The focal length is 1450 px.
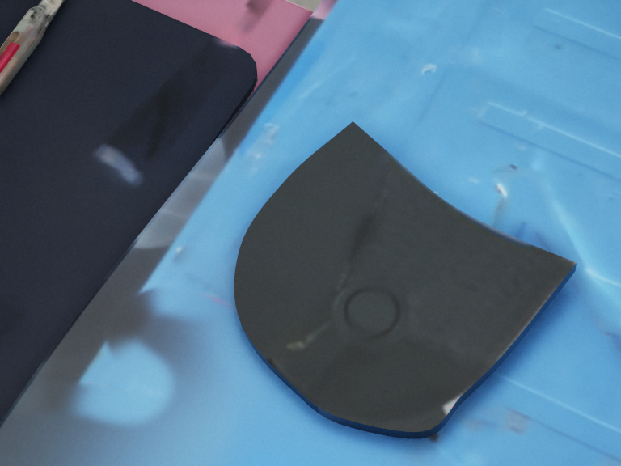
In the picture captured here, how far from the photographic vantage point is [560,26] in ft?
1.854

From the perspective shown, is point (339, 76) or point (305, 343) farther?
point (339, 76)

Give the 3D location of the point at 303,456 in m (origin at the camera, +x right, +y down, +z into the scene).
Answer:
(-0.002, 0.073, 0.476)

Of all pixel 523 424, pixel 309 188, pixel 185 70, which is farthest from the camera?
pixel 185 70

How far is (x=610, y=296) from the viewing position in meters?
0.504

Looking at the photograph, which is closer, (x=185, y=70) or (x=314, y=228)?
(x=314, y=228)

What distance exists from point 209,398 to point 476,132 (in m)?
0.144

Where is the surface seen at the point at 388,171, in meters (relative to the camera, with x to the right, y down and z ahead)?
(0.028, -0.022, 0.517)

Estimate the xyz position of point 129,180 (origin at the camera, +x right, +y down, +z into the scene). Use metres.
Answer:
(-0.072, -0.021, 0.580)

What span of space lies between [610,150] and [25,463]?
23.8 cm

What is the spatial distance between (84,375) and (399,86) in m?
0.163

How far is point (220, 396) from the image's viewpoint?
0.488 meters

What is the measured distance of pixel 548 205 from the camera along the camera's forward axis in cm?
52.3

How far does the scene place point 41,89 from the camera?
0.604 m

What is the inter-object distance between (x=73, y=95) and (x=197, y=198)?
0.103 metres

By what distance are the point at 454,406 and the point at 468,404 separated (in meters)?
0.012

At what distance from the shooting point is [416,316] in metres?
0.489

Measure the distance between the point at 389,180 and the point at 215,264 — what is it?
0.225 feet

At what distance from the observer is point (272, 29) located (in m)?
0.621

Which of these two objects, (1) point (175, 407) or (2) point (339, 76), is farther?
(2) point (339, 76)

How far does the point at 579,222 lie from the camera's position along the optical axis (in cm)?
51.9

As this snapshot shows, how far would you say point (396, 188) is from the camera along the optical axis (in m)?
0.513

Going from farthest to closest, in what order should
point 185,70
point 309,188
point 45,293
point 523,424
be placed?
point 185,70
point 45,293
point 309,188
point 523,424
